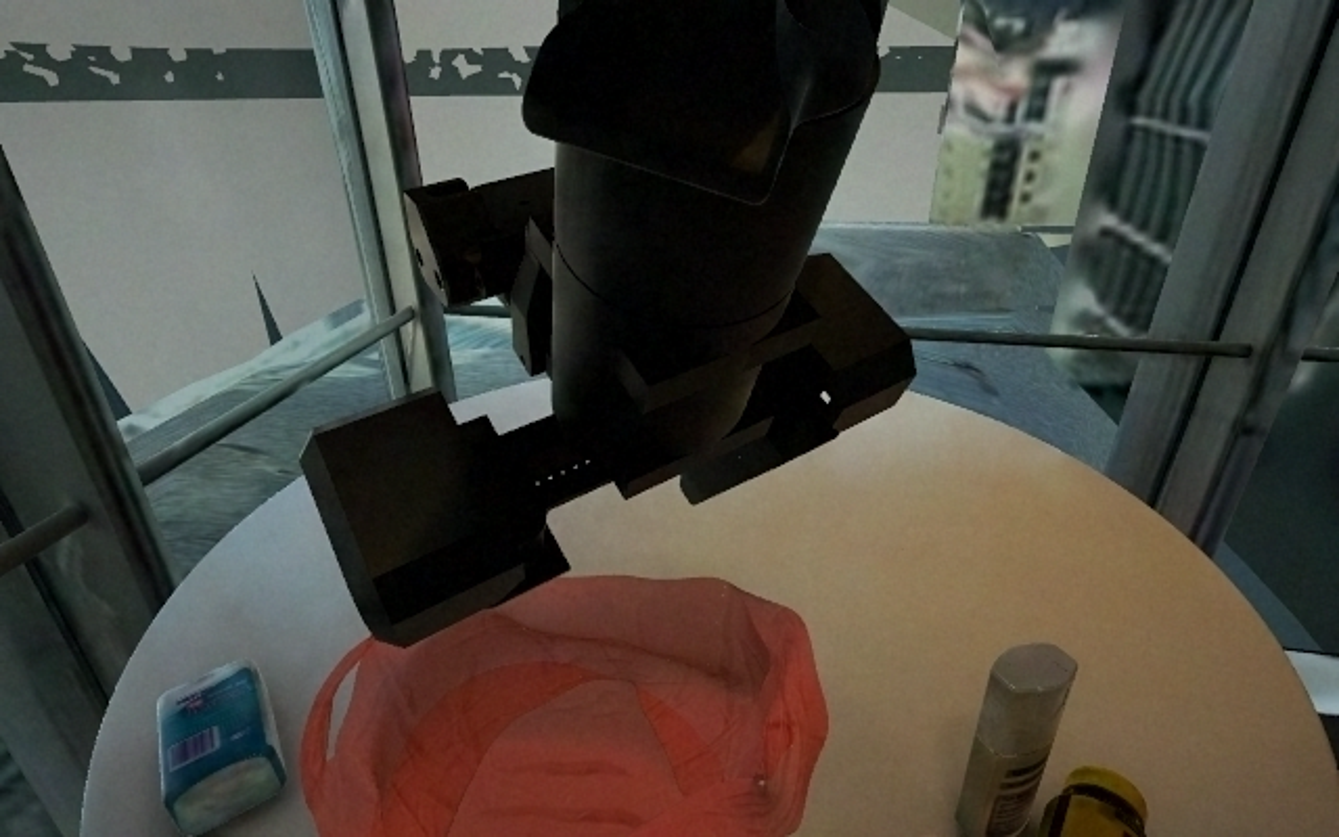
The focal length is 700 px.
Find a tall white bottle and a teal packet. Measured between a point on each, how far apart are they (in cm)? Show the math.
Tall white bottle: pixel (1001, 794), depth ≈ 37.4 cm
Teal packet: pixel (208, 783), depth ≈ 39.5 cm
Gap across the image ≈ 43.9 cm
Depth gap = 39.5 - 37.4 = 2.1 cm
Straight-line distance = √(gap across the image² + depth gap²) = √(43.9² + 2.1²) = 44.0 cm
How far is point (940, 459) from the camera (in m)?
0.78
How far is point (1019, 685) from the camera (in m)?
0.34
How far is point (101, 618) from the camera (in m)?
1.05
